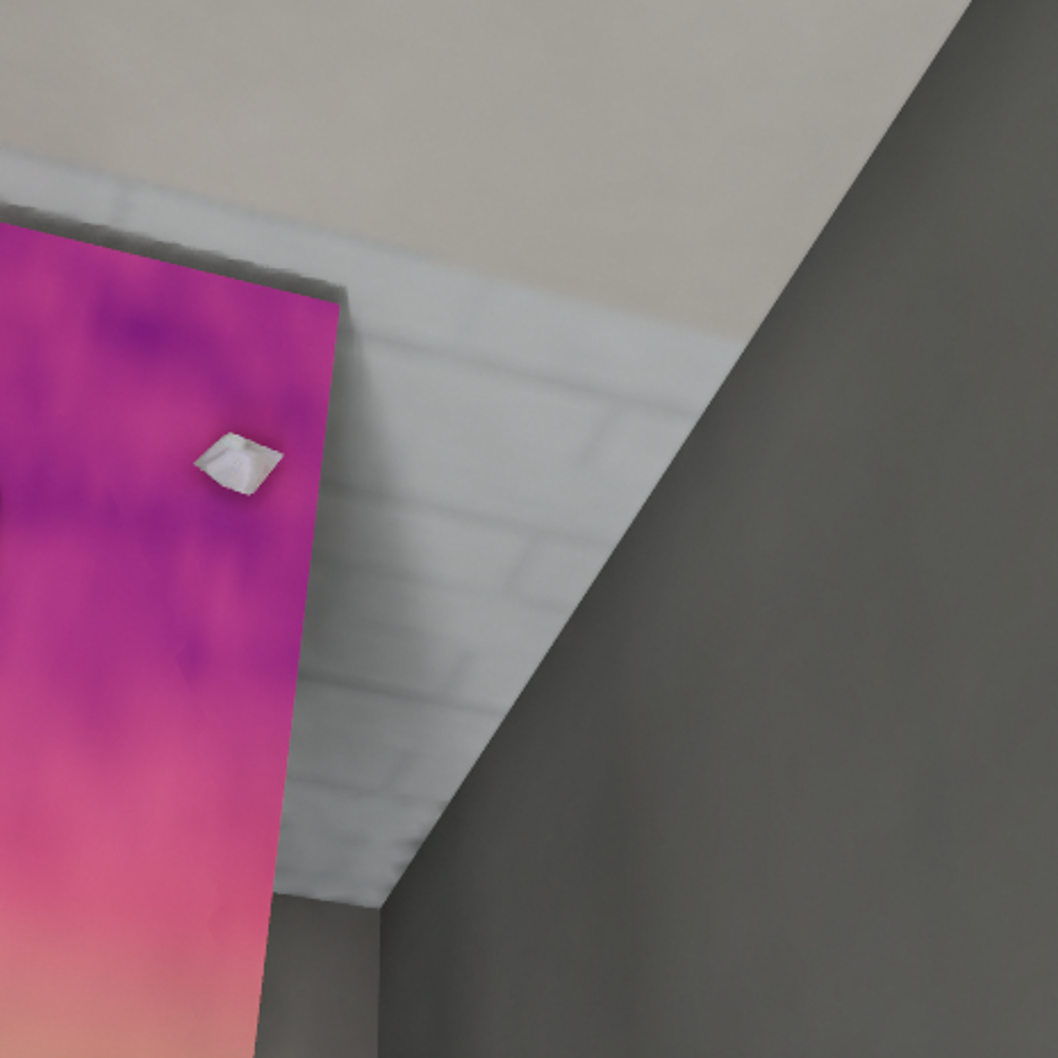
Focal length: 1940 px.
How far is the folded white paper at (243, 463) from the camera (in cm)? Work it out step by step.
True span ≈ 3.4 cm
Endpoints: (216, 441), (263, 479)
Apparent span = √((263 − 216)² + (479 − 441)²) = 60 px
Depth = focal length × true span / apparent span = 1940 × 3.4 / 60 = 109.9 cm
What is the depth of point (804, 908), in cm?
103.8
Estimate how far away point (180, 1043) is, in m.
0.869
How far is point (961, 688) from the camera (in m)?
0.932
